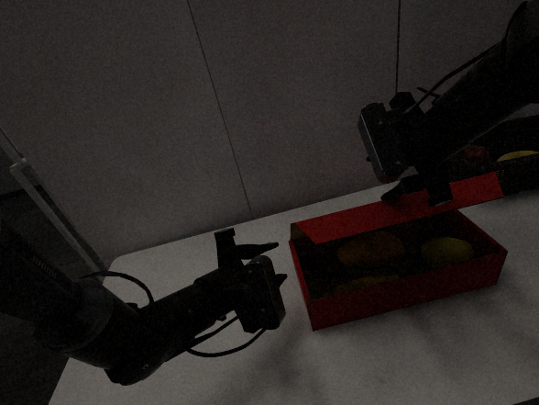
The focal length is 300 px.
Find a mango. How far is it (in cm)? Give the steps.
Pixel: (385, 253)
Opposite edges: (338, 255), (402, 244)
Apparent span = √((402 - 338)² + (255 - 244)²) = 65 px
Actual span ≈ 11.9 cm
Depth = focal length × actual span / apparent span = 300 × 11.9 / 65 = 54.9 cm
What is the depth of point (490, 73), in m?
0.25
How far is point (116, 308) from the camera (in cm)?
24.8
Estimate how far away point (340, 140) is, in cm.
74.2
